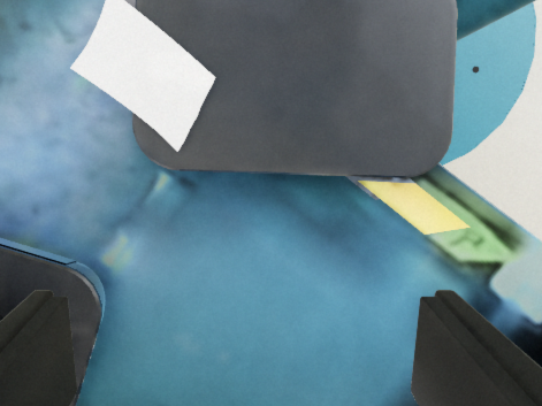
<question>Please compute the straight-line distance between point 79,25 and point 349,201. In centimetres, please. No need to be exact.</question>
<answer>19cm.</answer>
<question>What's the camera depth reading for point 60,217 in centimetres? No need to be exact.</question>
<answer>21cm.</answer>
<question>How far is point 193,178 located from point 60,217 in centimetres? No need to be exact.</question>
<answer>8cm.</answer>
